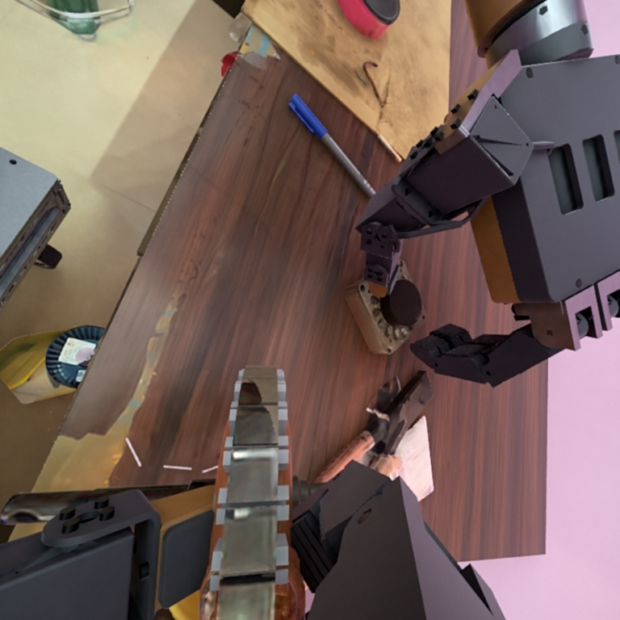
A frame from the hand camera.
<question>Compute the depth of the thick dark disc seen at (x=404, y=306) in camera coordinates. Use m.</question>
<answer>0.273 m, roughly.</answer>
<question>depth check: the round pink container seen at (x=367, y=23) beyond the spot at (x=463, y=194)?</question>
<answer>Yes</answer>
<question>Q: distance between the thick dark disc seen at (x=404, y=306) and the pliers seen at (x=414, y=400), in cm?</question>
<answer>Somewhere around 10.5 cm.</answer>
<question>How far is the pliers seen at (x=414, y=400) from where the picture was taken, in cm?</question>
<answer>The pliers seen at (x=414, y=400) sits about 30.0 cm away.</answer>
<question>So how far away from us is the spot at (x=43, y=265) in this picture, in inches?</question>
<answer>Looks like 29.9 in.</answer>
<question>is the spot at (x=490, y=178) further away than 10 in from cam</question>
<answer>No</answer>
